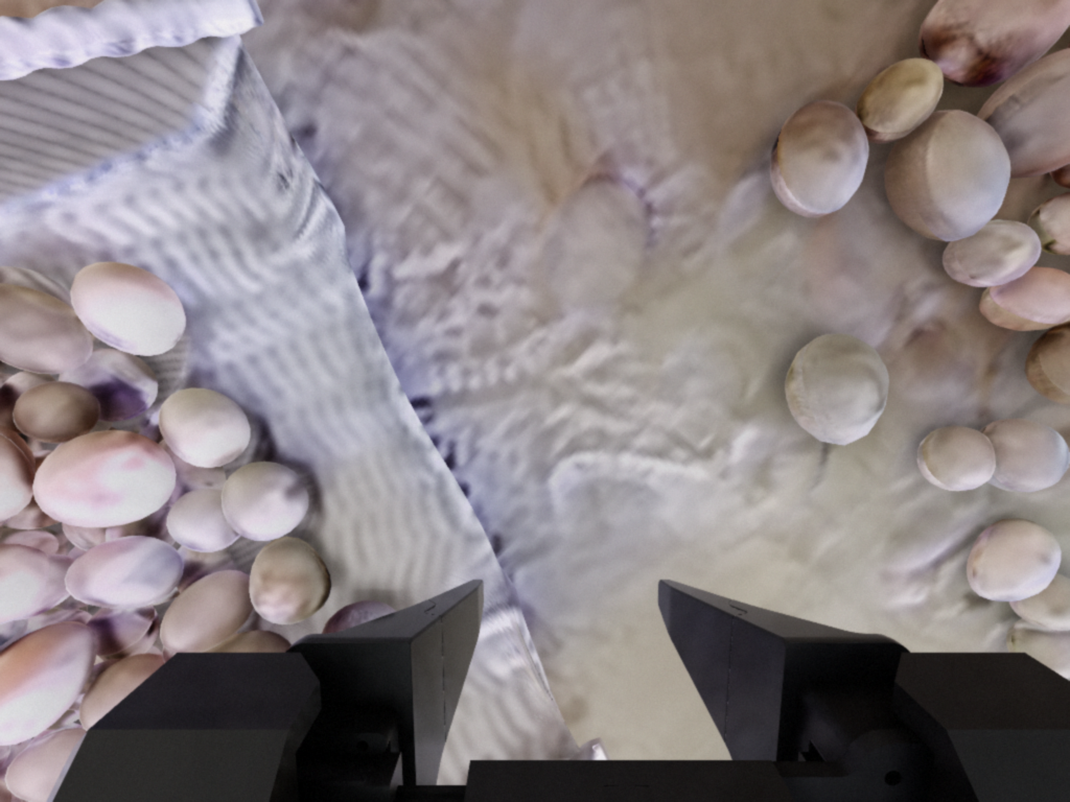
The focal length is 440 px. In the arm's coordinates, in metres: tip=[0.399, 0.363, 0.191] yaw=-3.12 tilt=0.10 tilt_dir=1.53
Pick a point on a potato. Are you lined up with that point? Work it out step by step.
Potato: at (998, 550)
Going straight down, the gripper lands at: (558, 481)
Gap right in the image: about 0.248 m
Gap up in the image: about -0.031 m
Image right, in the arm's axes = (cos(yaw), sin(yaw)) = (cos(-3.12), sin(-3.12)) = (-1.000, -0.022)
Image up, in the arm's axes = (-sin(yaw), cos(yaw)) = (0.022, -1.000)
Move = gap right * image right + gap up * image up = 0.248 * (-1.000, -0.022) + (-0.031) * (0.022, -1.000) = (-0.249, 0.026) m
Goal = tip + move = (0.399, 0.363) + (-0.249, 0.026) = (0.150, 0.389) m
Length of the move = sqrt((-0.249)^2 + 0.026^2) = 0.250 m
Lined up (within 0.02 m)? 0.250 >= 0.02, so no
